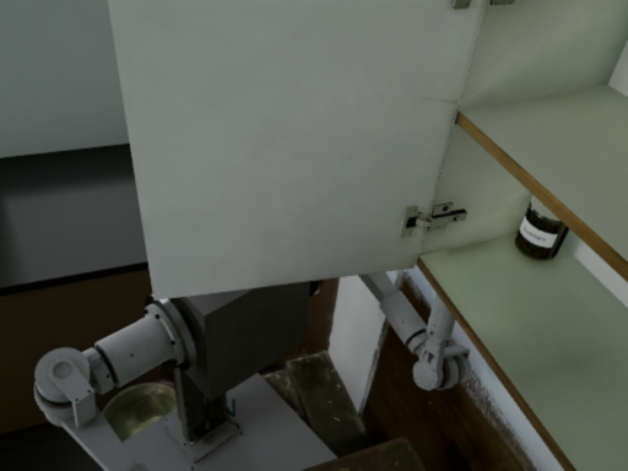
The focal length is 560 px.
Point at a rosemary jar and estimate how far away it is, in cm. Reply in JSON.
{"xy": [530, 234], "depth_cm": 97.0}
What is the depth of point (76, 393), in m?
0.91
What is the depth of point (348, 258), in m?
0.94
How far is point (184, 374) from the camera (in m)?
1.51
